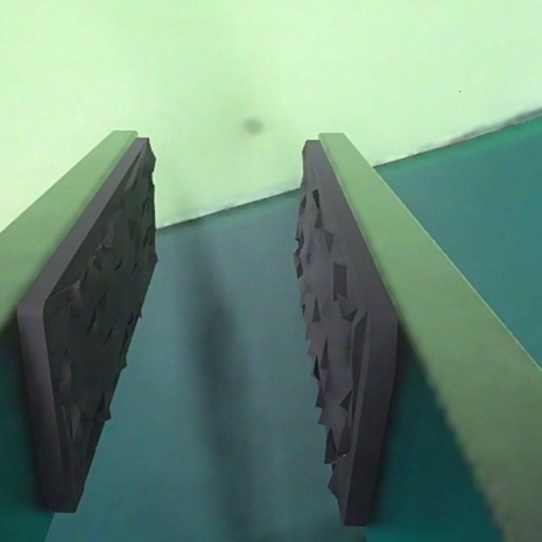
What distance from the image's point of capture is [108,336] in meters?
0.061

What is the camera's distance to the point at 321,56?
0.143 metres

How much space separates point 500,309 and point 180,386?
0.082 m

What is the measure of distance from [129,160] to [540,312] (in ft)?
0.377

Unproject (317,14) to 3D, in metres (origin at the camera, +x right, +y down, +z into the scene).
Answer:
(0.012, -0.065, 0.142)

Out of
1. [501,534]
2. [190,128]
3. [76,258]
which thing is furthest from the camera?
[190,128]

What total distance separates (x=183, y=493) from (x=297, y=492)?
0.095 ft

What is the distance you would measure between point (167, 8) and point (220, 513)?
0.130 metres

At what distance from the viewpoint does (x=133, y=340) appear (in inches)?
5.74

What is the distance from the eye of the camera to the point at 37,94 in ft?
0.463

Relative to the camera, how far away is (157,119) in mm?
142

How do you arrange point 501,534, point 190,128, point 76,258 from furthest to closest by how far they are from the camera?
point 190,128, point 76,258, point 501,534

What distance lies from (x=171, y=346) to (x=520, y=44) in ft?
0.375

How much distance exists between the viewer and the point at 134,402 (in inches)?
5.75

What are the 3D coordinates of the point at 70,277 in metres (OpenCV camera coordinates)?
(-0.017, 0.001, 0.048)

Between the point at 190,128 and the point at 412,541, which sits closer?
the point at 412,541

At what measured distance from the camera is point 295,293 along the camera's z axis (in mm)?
146

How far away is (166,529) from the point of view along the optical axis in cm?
14.7

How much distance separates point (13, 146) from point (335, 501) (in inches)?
4.82

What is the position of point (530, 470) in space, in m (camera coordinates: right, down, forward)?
(0.012, 0.009, 0.029)

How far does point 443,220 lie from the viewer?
0.482 feet

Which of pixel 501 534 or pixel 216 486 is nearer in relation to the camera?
pixel 501 534
